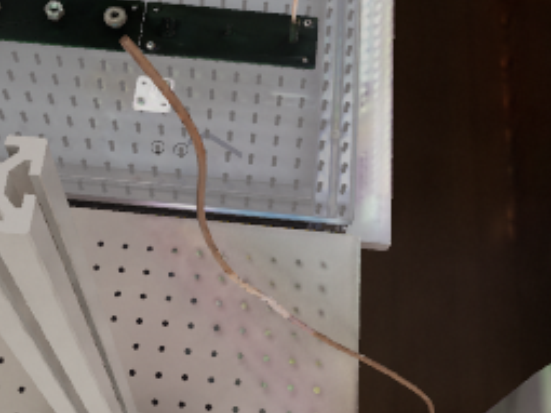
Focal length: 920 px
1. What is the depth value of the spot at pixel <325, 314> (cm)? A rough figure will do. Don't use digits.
Ninety-two centimetres.
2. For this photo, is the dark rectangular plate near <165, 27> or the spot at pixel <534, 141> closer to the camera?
The dark rectangular plate near <165, 27>.
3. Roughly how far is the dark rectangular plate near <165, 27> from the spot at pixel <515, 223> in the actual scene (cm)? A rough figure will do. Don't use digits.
One hundred one centimetres.
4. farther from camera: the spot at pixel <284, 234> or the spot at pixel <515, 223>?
The spot at pixel <515, 223>.
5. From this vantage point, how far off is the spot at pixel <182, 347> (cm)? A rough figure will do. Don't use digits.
Ninety centimetres.
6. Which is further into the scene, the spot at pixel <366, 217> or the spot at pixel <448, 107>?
The spot at pixel <448, 107>.
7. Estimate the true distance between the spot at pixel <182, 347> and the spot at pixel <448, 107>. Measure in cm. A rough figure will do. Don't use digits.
One hundred sixteen centimetres.
